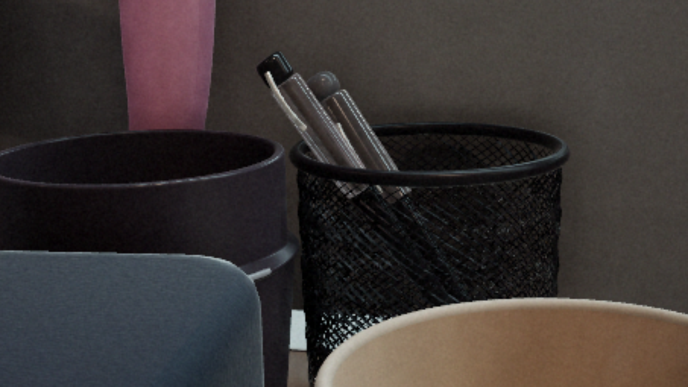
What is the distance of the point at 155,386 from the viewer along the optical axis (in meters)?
0.189

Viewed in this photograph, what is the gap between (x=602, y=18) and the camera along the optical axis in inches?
14.53

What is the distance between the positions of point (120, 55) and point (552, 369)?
26.2 centimetres

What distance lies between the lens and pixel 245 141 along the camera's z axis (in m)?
0.348

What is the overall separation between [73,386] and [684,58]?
0.252m

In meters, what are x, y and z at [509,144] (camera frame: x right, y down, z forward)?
(0.058, -0.017, 0.387)

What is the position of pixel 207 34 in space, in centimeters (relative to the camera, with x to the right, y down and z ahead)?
(-4.5, -5.2, 35.9)

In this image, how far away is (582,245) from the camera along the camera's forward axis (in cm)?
38.9

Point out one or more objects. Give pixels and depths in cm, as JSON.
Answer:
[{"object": "black mesh pen holder", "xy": [395, 129], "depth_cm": 38.4}]

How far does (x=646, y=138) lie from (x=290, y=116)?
0.127 meters

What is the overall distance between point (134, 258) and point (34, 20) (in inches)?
7.68

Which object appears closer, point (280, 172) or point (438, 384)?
point (438, 384)

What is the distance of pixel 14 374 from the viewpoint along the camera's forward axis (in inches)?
7.51

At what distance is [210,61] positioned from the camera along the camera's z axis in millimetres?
364

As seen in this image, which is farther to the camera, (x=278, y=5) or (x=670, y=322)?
(x=278, y=5)

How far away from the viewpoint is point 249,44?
40.3 centimetres

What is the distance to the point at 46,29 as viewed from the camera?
42.3 centimetres
